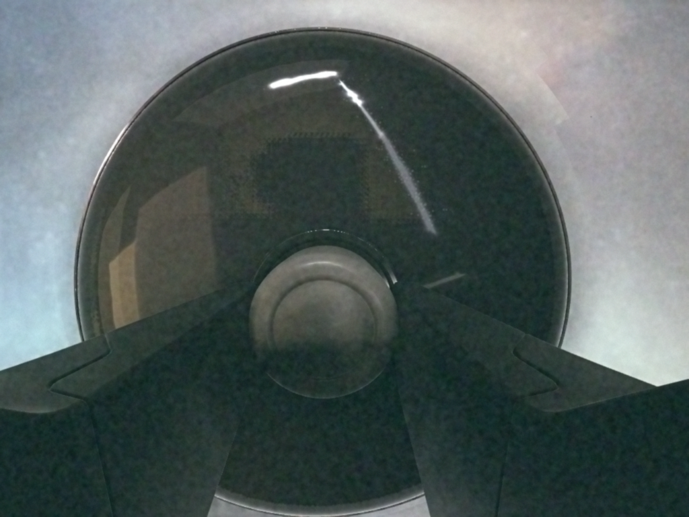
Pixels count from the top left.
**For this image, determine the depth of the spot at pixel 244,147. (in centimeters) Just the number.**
9.0

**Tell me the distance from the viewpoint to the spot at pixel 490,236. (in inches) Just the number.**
3.7

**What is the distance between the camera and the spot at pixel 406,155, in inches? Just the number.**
3.6

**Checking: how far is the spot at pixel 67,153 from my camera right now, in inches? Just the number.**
4.5

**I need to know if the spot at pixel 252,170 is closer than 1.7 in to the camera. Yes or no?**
no

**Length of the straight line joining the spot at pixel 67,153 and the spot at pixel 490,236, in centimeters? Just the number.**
10.6

